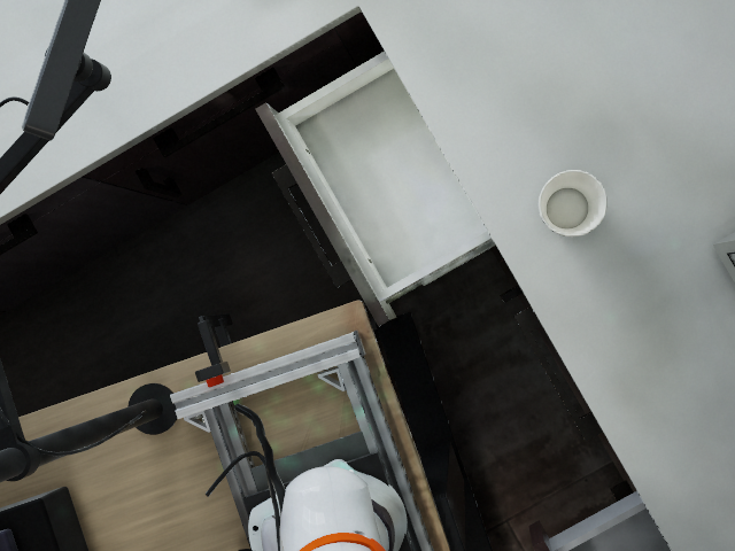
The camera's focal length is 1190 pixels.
Between the spot at pixel column 136, row 168 and the paper cup seen at column 563, row 208, the lens is nearest to the paper cup seen at column 563, row 208.
From the lens, the spot at pixel column 430, row 46 is about 1.71 m away.
The vector from the paper cup seen at column 563, row 208 to the spot at pixel column 183, row 189 has a length of 0.94 m.
From the viewpoint of this photo, the spot at pixel column 258, row 455 is 1.57 m away.
Depth-wise, of the spot at pixel column 614, row 163 and the spot at pixel column 129, row 343, the nearer is the spot at pixel column 614, row 163.
The camera sees the spot at pixel column 183, row 189 at a depth of 2.36 m.
Relative to the camera, the spot at pixel column 224, row 222 sits at a depth of 2.62 m.
